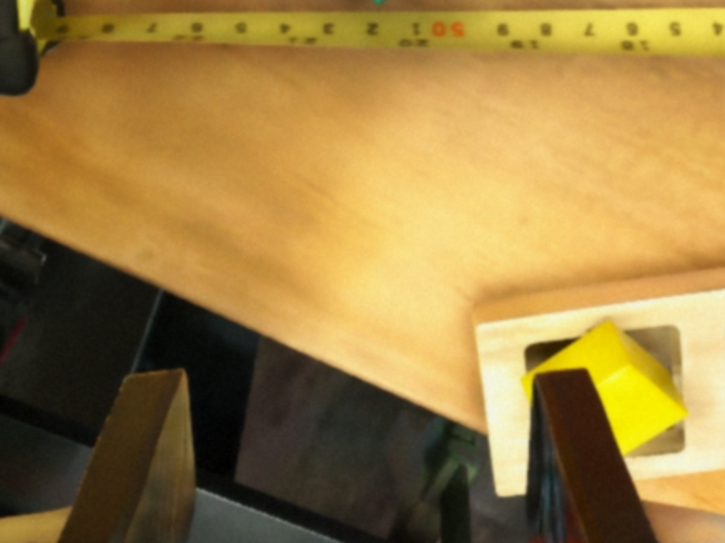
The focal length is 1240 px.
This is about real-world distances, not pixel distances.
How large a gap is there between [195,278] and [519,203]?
0.086 metres

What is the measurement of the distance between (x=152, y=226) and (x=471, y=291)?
84 millimetres

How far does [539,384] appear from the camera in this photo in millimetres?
149

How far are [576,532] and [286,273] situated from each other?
7.80 inches

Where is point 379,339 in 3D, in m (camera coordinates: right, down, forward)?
(0.005, 0.018, 0.329)

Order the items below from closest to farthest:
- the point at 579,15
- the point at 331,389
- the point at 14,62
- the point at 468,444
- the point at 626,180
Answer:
the point at 14,62, the point at 579,15, the point at 626,180, the point at 468,444, the point at 331,389

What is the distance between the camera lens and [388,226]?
0.315 meters

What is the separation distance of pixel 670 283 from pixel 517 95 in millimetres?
62

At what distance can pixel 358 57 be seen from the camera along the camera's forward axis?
0.975ft

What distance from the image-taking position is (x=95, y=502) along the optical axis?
0.127 meters

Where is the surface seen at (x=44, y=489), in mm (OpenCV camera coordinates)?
(-133, 91, 516)

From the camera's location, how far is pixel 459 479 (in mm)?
570

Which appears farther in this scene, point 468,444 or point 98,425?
point 98,425

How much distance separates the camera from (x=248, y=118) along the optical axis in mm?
304

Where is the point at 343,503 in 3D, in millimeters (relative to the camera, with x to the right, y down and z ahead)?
(-22, 265, 1402)

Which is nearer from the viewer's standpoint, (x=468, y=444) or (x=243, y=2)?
(x=243, y=2)

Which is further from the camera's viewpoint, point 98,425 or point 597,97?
point 98,425

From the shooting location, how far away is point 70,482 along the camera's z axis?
20.24 inches

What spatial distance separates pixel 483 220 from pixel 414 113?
33mm

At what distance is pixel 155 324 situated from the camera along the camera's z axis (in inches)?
30.75

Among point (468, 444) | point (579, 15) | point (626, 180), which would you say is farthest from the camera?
point (468, 444)

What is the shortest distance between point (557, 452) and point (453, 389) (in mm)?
199

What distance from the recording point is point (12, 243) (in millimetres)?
545
